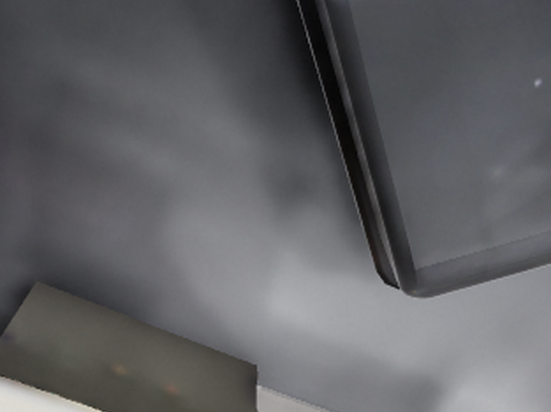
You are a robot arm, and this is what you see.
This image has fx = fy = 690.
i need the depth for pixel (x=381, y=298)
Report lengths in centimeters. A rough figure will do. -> 28cm
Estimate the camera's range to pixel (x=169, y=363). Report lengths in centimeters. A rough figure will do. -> 26cm
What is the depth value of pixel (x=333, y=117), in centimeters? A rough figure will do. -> 22cm
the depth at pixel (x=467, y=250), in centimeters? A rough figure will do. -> 19cm
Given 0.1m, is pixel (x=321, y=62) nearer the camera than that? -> No
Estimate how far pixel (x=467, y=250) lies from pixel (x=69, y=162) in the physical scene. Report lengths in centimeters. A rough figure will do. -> 15cm
